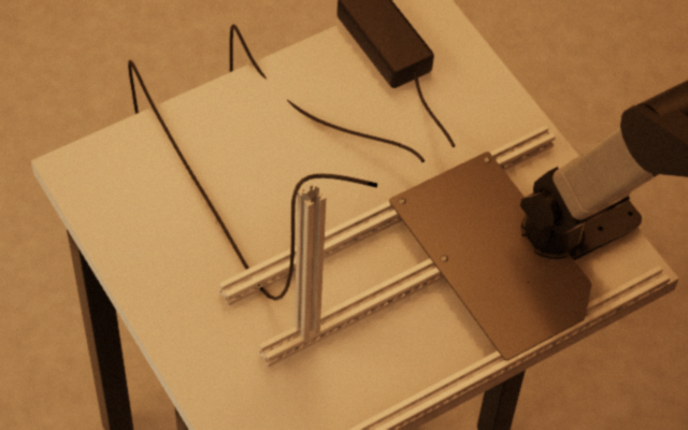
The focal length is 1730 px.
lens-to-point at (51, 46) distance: 2.84m
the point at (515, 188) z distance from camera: 1.91m
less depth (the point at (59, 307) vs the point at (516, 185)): The point at (516, 185)
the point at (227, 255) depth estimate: 1.87m
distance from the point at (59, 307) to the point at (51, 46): 0.50m
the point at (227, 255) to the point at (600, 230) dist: 0.41m
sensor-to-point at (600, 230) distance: 1.89m
